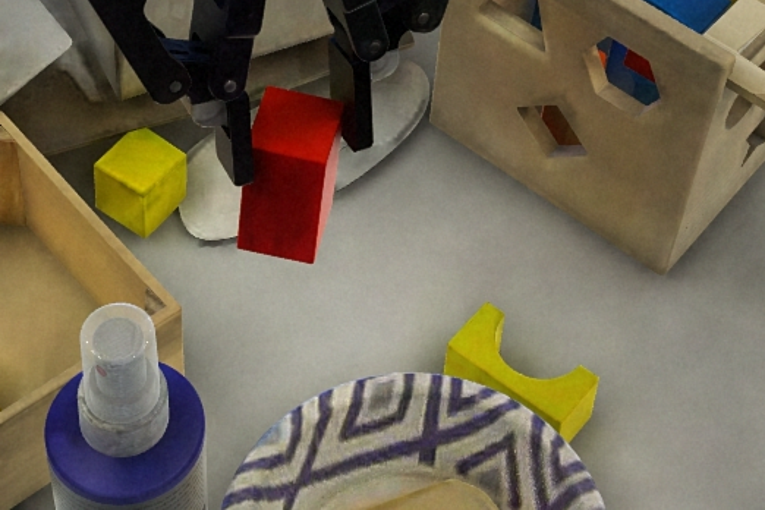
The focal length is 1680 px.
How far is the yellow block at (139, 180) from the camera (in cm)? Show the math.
Real size ≈ 4.2 cm
Opposite edges: (114, 218), (166, 140)
Size in pixels = √((166 − 114)² + (218 − 140)²) = 94 px
Depth = focal length × real size ÷ size in pixels = 1680 × 4.2 ÷ 94 = 75.1 cm
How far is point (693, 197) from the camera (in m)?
0.738
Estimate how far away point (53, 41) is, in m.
0.708
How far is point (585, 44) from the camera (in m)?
0.714
